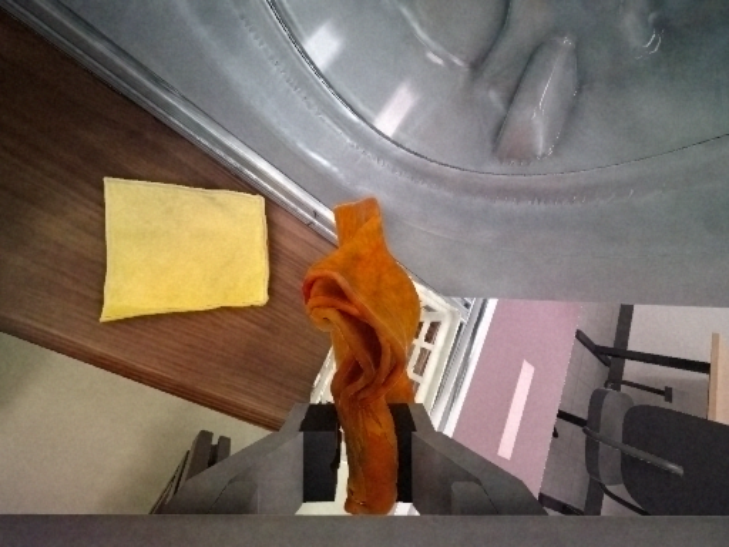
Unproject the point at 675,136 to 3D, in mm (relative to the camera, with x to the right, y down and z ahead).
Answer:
(129, -57, 101)

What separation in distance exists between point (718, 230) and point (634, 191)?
1.26 inches

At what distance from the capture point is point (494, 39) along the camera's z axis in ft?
0.522

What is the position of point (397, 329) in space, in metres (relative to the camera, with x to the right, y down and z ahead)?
(0.008, 0.014, 0.060)

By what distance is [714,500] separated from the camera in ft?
3.022

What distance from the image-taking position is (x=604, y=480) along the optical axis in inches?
49.27

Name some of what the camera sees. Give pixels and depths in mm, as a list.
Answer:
- yellow cloth (144, 232): 175 mm
- orange cloth (360, 308): 56 mm
- white plastic basket (437, 349): 230 mm

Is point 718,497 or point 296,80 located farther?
point 718,497

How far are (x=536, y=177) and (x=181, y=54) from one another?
202 mm

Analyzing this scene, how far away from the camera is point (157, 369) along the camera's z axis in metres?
0.180

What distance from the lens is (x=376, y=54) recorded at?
16.0cm

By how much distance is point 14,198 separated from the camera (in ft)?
0.505

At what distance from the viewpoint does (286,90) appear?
14.6 centimetres

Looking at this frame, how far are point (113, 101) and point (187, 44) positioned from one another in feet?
0.356

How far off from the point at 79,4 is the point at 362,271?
225mm

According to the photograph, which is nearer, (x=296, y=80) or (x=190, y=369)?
(x=296, y=80)

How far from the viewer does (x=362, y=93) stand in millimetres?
156

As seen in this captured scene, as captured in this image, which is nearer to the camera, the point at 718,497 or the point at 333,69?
the point at 333,69
